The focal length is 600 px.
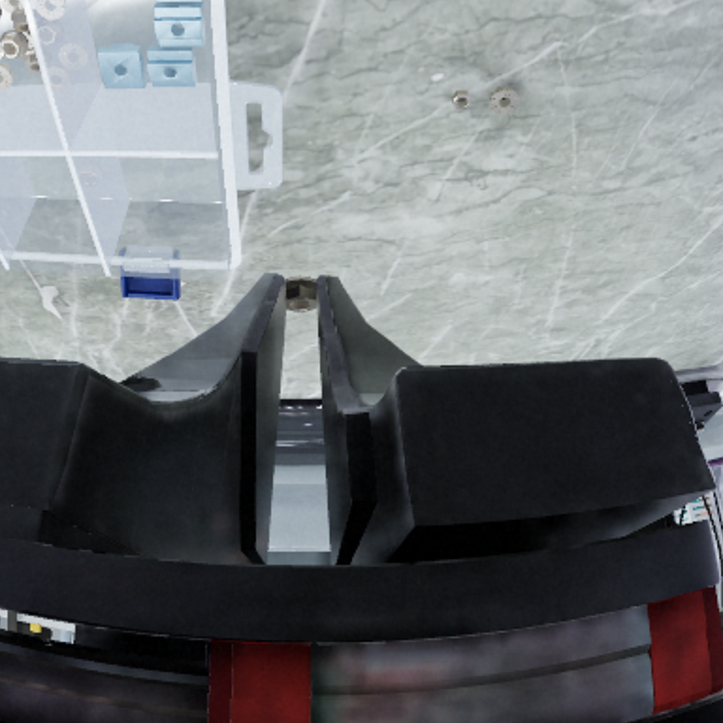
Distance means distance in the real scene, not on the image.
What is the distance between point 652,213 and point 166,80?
228mm

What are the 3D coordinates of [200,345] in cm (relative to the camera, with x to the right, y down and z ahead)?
(-2.6, -0.2, 9.5)

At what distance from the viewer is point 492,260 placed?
0.288m

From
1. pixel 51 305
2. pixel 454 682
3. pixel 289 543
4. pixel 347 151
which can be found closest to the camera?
pixel 454 682

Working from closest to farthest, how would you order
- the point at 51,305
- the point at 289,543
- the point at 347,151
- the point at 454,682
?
the point at 454,682 → the point at 347,151 → the point at 51,305 → the point at 289,543

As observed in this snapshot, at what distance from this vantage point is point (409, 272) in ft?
0.964

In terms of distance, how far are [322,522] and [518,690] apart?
73.1cm

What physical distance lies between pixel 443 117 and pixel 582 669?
0.213 meters

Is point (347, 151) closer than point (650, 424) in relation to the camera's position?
No

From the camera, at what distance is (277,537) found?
0.827 meters

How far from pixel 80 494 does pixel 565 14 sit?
8.11 inches

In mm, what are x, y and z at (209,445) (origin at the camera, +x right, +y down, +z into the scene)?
(-19, 11, 74)

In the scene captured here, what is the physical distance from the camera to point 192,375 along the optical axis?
8.1cm

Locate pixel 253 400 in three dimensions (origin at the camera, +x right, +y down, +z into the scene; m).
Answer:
(-0.017, 0.006, 0.096)

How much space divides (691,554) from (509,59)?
200mm

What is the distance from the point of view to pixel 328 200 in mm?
248

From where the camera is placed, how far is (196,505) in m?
0.068

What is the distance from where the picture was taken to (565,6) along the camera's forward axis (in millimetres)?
169

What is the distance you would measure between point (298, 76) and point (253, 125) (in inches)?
1.14

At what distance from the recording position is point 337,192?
24.5 centimetres

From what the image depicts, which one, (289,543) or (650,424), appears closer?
(650,424)

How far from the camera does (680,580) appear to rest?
0.030m

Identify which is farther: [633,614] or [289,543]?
[289,543]
